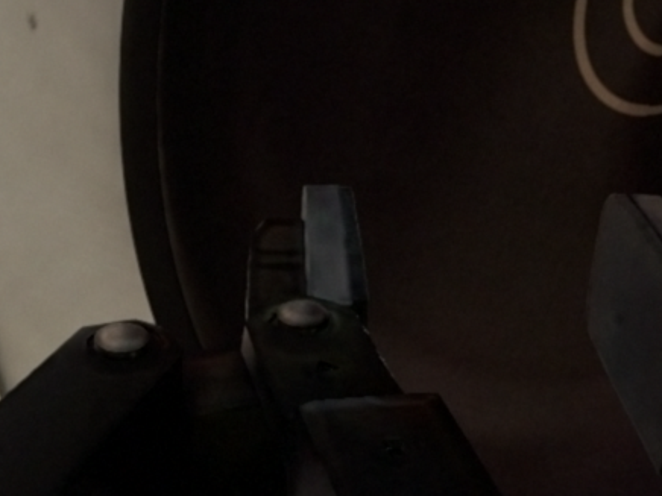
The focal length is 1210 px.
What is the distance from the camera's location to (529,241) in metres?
0.33

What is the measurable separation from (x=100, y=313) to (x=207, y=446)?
176 millimetres

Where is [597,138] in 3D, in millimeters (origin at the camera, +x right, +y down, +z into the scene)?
(68, -28, 320)

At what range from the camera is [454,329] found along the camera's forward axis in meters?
0.33

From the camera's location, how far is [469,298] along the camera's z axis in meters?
0.33

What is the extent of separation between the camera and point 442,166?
1.002 feet

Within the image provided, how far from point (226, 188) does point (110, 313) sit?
0.144ft

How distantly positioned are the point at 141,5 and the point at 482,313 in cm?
15.9

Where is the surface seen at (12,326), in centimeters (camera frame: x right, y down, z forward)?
(-7.6, 1.9, 28.2)

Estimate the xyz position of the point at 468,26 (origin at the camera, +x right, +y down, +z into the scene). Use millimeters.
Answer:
(32, -52, 292)

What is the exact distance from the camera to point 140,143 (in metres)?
0.21

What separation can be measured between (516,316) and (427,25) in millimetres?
90

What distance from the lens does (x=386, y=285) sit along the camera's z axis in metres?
0.31

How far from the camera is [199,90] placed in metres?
0.26

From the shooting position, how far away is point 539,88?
1.007ft

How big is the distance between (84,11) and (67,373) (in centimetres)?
16.0

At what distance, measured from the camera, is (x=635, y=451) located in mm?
360

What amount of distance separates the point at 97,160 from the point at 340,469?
0.19 metres
